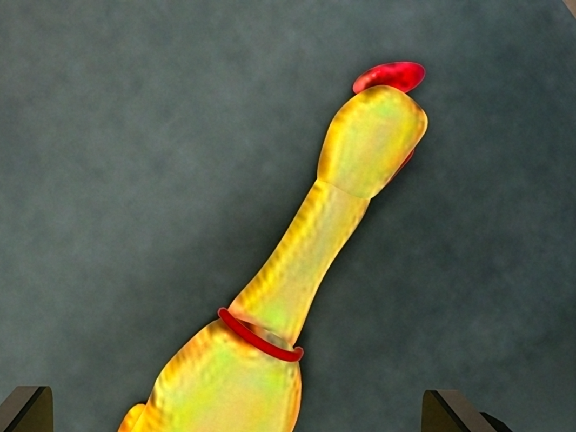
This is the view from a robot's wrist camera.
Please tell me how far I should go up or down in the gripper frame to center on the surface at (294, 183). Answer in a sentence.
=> For the arm to point straight at the surface at (294, 183), its up/down shift in the gripper's own frame is 4.5 cm up.
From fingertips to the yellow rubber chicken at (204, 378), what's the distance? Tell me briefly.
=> Around 13.6 cm to the yellow rubber chicken.
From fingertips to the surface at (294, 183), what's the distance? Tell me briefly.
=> Around 18.9 cm to the surface at (294, 183).
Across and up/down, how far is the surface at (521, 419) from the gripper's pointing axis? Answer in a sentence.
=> To center the surface at (521, 419) on the tool axis, the gripper moves 15.9 cm right and 8.6 cm down.
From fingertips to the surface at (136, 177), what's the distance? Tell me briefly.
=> Around 19.3 cm to the surface at (136, 177).
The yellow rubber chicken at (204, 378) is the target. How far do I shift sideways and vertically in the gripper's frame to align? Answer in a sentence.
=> The gripper should go 1.4 cm left and 4.2 cm down.
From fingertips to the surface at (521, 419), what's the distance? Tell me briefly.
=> Around 25.5 cm to the surface at (521, 419).
